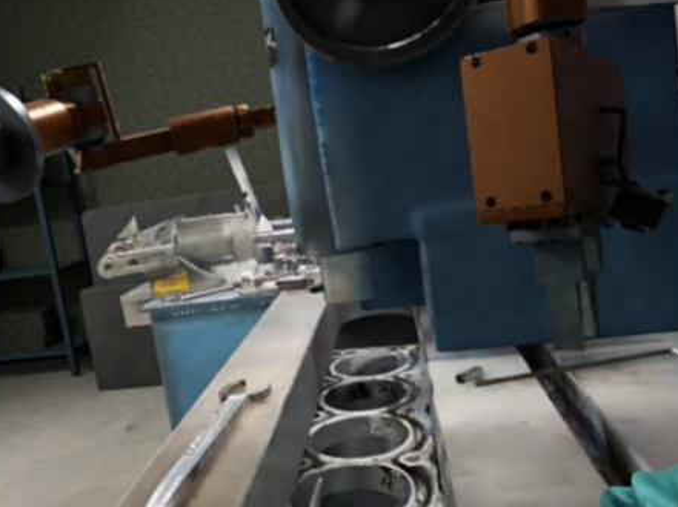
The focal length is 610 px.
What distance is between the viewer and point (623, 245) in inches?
19.16

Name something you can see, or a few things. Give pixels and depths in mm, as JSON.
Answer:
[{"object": "silver spanner", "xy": [192, 460], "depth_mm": 350}]

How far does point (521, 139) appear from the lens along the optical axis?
0.296 m

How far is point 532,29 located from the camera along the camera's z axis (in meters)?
0.349

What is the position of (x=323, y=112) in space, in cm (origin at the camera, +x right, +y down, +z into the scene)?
(-1.4, -11.1, 48.9)

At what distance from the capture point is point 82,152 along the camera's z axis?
0.986 metres

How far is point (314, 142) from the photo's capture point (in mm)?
529

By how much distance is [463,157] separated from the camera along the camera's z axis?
48.6 cm

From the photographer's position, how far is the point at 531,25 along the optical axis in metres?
0.357

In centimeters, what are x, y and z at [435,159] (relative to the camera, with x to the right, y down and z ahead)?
(7.4, -7.3, 48.8)

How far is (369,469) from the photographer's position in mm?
472
